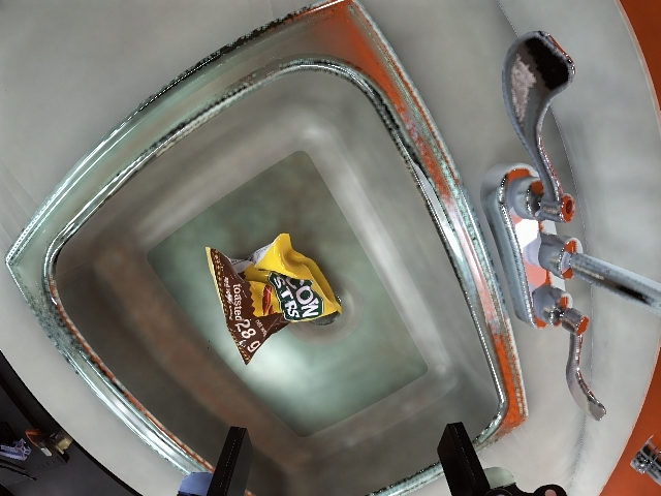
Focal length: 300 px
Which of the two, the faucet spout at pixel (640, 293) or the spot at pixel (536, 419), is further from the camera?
the spot at pixel (536, 419)
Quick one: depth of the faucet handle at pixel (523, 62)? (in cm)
approx. 9.7 cm
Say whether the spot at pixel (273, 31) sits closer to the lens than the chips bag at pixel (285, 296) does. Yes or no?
yes
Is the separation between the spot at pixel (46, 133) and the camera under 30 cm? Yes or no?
yes
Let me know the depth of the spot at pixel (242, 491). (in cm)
approx. 8.7 cm
